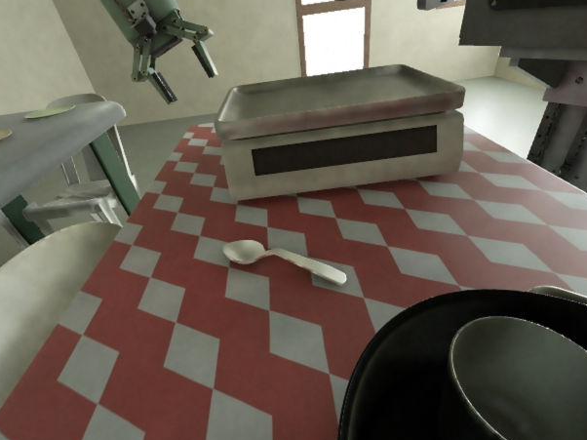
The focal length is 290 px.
**Question:** In terms of depth, which comes first from the camera: the weighing scale tray @ column 344, row 96 or the green plate @ column 51, row 110? Reply in plain English.
**Answer:** The weighing scale tray, by the look of it.

**Question:** Out of the surface at column 99, row 109 and the surface at column 409, row 202, which one is the farther away? Reply in plain English.
**Answer:** I'd go with the surface at column 99, row 109.

**Question:** If I'm looking through this camera, how far away is the surface at column 482, row 3? Reply in plain English.
**Answer:** That's 0.415m.

**Question:** Tell me if the surface at column 574, row 244 is beyond 0.2m from the camera. (Y/N)
**Answer:** Y

